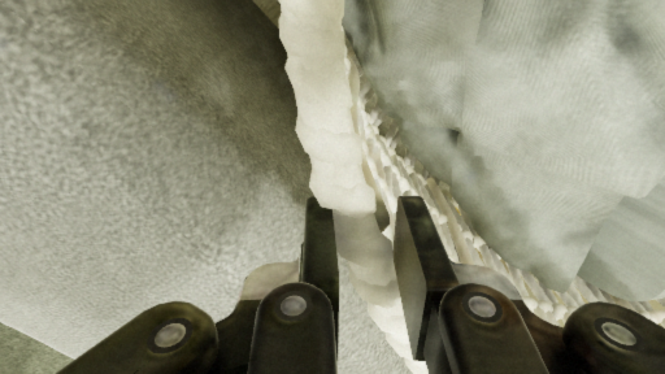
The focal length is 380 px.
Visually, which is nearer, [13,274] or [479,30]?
[479,30]

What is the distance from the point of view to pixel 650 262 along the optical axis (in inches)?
10.84

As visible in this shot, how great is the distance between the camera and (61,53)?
18.1 cm

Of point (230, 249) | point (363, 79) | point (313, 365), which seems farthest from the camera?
point (363, 79)

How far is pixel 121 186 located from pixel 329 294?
0.17m

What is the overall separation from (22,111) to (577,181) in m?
0.29

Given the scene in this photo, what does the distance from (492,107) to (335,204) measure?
15.7cm

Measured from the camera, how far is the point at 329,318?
2.38 inches

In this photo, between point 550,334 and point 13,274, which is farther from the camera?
point 13,274

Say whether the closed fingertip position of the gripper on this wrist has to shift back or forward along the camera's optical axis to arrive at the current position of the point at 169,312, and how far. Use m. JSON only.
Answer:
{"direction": "back", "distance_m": 0.048}

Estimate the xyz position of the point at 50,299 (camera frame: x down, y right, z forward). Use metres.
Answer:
(0.073, -0.184, 0.250)

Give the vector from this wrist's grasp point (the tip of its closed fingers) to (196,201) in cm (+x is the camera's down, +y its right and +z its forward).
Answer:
(-0.3, -8.7, 11.0)

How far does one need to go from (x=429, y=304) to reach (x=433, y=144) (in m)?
0.24

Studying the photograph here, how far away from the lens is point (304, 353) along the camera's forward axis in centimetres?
5.4

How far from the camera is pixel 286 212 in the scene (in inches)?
9.87

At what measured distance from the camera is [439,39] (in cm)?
20.8

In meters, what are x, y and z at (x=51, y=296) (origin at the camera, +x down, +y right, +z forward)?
(0.071, -0.182, 0.248)

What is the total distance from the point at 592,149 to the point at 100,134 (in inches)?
9.82

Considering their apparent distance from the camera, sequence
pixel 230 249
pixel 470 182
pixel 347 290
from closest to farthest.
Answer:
pixel 230 249
pixel 347 290
pixel 470 182

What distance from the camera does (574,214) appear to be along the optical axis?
25.5cm

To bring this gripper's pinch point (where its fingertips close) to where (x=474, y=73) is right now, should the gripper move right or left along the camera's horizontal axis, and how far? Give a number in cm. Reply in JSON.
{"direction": "right", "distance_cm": 6.8}

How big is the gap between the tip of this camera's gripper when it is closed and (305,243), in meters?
0.03

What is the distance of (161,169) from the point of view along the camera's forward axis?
0.682 feet

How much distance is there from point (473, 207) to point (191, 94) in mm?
223

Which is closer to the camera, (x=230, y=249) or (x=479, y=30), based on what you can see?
(x=479, y=30)

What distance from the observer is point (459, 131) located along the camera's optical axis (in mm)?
277

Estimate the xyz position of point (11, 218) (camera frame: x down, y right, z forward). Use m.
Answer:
(0.017, -0.176, 0.210)
